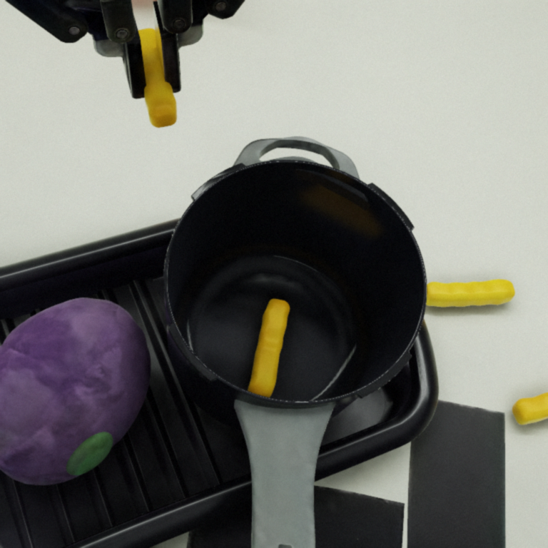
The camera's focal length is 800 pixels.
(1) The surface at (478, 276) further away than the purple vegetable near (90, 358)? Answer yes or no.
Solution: Yes
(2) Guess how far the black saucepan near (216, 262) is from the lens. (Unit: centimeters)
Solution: Around 42.5 centimetres.
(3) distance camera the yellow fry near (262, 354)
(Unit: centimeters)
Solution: Close to 39.9 centimetres.
